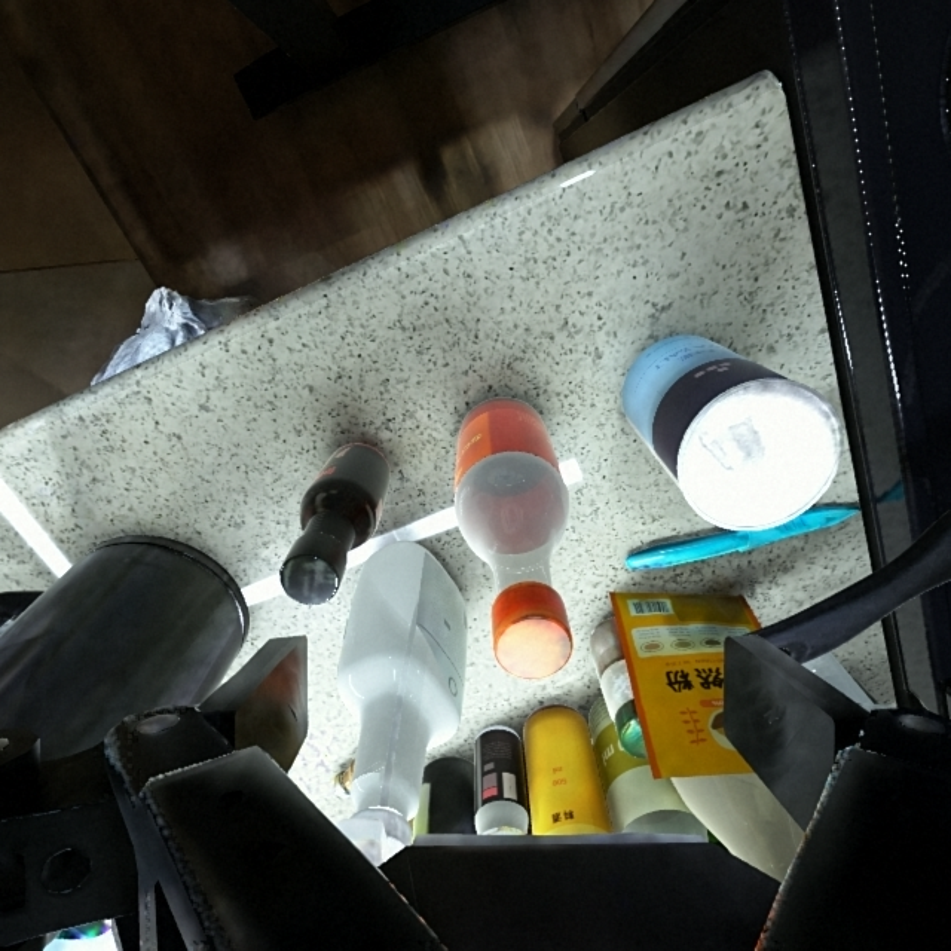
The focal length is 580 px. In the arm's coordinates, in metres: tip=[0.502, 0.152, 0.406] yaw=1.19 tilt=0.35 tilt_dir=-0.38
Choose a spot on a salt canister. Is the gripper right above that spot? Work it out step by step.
Salt canister: at (722, 415)
Going straight down, the gripper lands at: (485, 363)
Error right in the image ≈ 0.120 m
Error up in the image ≈ 0.002 m
Image right, in the arm's axes = (cos(yaw), sin(yaw)) = (cos(1.19), sin(1.19)) = (0.372, 0.928)
Image up, in the arm's axes = (-sin(yaw), cos(yaw)) = (-0.928, 0.372)
Move = error right · image right + error up · image up = 0.120 · (0.372, 0.928) + 0.002 · (-0.928, 0.372) = (0.043, 0.112) m
Target = tip + move = (0.502, 0.152) + (0.043, 0.112) = (0.545, 0.264) m
Distance to move = √(0.043² + 0.112²) = 0.120 m
Lined up (within 0.02 m)? 0.120 ≥ 0.02, so no
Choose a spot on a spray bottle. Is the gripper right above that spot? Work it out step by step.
Spray bottle: at (396, 644)
Going straight down, the gripper lands at: (485, 363)
Error right in the image ≈ -0.058 m
Error up in the image ≈ -0.149 m
Image right, in the arm's axes = (cos(yaw), sin(yaw)) = (cos(1.19), sin(1.19)) = (0.372, 0.928)
Image up, in the arm's axes = (-sin(yaw), cos(yaw)) = (-0.928, 0.372)
Move = error right · image right + error up · image up = -0.058 · (0.372, 0.928) + (-0.149) · (-0.928, 0.372) = (0.117, -0.109) m
Target = tip + move = (0.502, 0.152) + (0.117, -0.109) = (0.619, 0.043) m
Distance to move = √(0.117² + (-0.109)²) = 0.160 m
Lined up (within 0.02 m)? 0.160 ≥ 0.02, so no
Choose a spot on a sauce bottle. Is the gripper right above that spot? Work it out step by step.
Sauce bottle: at (501, 473)
Going straight down, the gripper lands at: (485, 363)
Error right in the image ≈ 0.006 m
Error up in the image ≈ -0.029 m
Image right, in the arm's axes = (cos(yaw), sin(yaw)) = (cos(1.19), sin(1.19)) = (0.372, 0.928)
Image up, in the arm's axes = (-sin(yaw), cos(yaw)) = (-0.928, 0.372)
Move = error right · image right + error up · image up = 0.006 · (0.372, 0.928) + (-0.029) · (-0.928, 0.372) = (0.029, -0.005) m
Target = tip + move = (0.502, 0.152) + (0.029, -0.005) = (0.531, 0.147) m
Distance to move = √(0.029² + (-0.005)²) = 0.029 m
Lined up (within 0.02 m)? 0.029 ≥ 0.02, so no
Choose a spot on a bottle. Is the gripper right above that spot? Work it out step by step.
Bottle: at (557, 754)
Going straight down, the gripper lands at: (485, 363)
Error right in the image ≈ 0.062 m
Error up in the image ≈ -0.324 m
Image right, in the arm's axes = (cos(yaw), sin(yaw)) = (cos(1.19), sin(1.19)) = (0.372, 0.928)
Image up, in the arm's axes = (-sin(yaw), cos(yaw)) = (-0.928, 0.372)
Move = error right · image right + error up · image up = 0.062 · (0.372, 0.928) + (-0.324) · (-0.928, 0.372) = (0.324, -0.063) m
Target = tip + move = (0.502, 0.152) + (0.324, -0.063) = (0.826, 0.089) m
Distance to move = √(0.324² + (-0.063)²) = 0.330 m
Lined up (within 0.02 m)? 0.330 ≥ 0.02, so no
